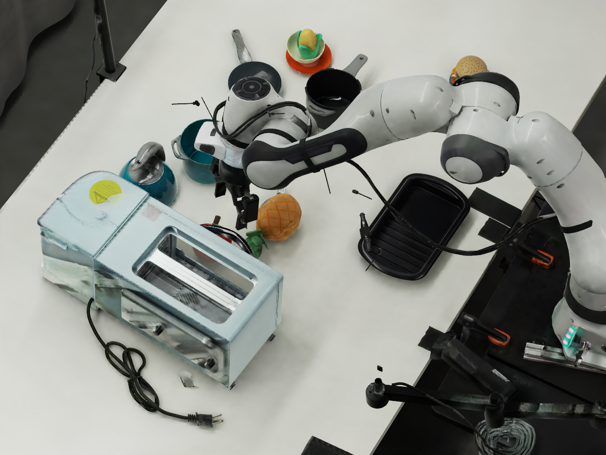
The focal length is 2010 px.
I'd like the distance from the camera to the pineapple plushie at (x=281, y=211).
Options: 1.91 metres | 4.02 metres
4.02 metres
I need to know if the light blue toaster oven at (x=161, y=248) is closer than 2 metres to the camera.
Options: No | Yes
No
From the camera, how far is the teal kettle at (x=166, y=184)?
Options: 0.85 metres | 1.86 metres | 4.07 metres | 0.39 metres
4.07 metres
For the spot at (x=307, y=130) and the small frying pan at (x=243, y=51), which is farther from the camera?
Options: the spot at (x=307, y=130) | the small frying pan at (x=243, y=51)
the small frying pan at (x=243, y=51)
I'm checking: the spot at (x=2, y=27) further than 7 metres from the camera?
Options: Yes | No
No
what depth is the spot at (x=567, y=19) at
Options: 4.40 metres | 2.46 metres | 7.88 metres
4.40 metres
